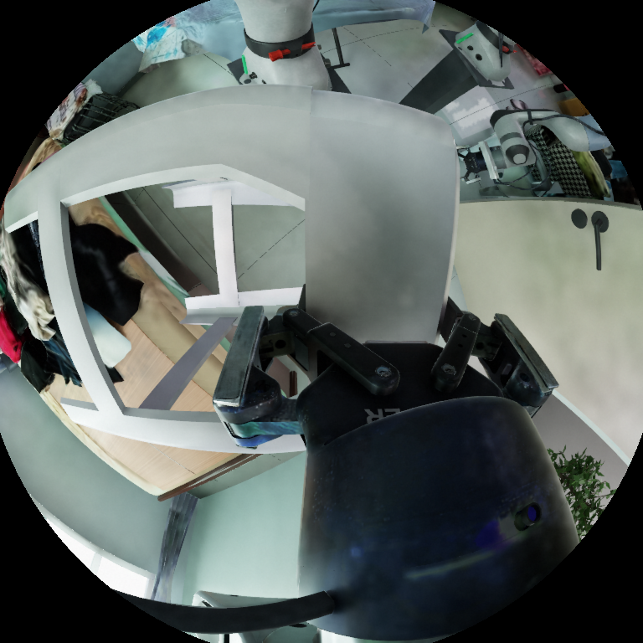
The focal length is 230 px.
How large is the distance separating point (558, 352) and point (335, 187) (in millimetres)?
1182

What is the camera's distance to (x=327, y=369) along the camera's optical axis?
0.287 feet

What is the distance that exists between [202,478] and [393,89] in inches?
100.21

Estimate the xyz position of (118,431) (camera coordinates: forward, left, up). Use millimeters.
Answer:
(165, 218, -118)

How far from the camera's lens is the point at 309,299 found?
0.118 m

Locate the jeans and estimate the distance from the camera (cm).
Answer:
(68, 375), 69.7 cm

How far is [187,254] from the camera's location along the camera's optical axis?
1.073 meters

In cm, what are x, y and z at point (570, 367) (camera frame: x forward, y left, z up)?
(57.6, -106.1, -19.4)

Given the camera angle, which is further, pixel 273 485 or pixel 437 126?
pixel 273 485

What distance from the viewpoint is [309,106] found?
0.078m

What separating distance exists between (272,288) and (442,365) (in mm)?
1176

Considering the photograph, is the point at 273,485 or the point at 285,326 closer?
the point at 285,326

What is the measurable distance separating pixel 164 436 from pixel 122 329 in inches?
32.44

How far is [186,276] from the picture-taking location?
1021 mm

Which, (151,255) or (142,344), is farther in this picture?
(151,255)

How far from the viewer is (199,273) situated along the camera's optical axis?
3.670 ft

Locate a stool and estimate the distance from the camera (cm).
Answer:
[408, 162], 9.1 cm

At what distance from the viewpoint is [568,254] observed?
42.8 centimetres

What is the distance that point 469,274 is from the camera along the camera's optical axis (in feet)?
3.729
